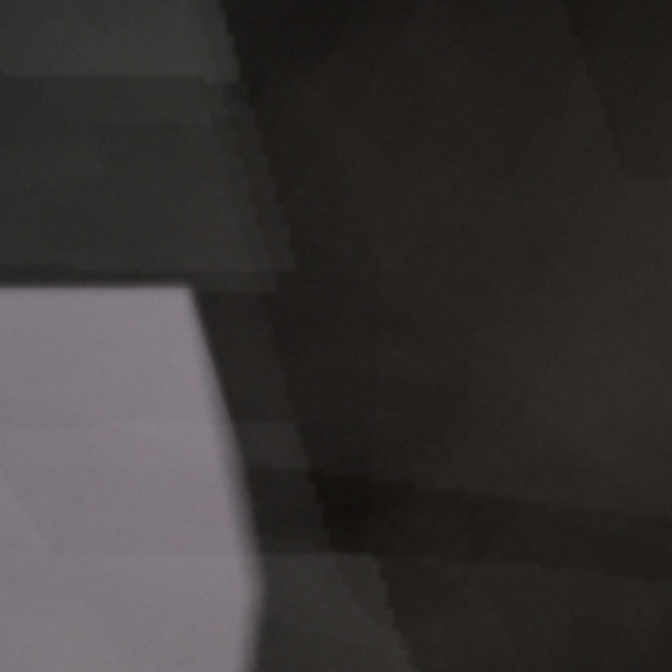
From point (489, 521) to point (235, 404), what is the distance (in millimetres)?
12

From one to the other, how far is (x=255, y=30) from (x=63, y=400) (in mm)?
13

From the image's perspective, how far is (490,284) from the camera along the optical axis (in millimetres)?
21

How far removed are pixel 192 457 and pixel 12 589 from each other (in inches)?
0.40

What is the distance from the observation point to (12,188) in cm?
1.8

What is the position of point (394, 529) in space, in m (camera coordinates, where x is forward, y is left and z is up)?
(0.026, -0.002, -0.008)

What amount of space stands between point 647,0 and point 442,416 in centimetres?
1.4

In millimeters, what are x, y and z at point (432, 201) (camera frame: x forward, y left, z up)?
(20, -3, 4)

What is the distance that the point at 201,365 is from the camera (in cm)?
2.2

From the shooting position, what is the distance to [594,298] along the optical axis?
2.2 centimetres

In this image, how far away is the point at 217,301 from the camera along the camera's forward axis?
0.81 inches

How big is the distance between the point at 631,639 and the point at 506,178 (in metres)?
0.024

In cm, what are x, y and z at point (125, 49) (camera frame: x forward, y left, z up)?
(1.7, 0.6, 0.8)

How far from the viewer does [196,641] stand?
2.9cm

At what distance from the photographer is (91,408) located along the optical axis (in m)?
0.022

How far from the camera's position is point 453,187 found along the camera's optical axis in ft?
0.064

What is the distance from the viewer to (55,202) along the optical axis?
19 mm
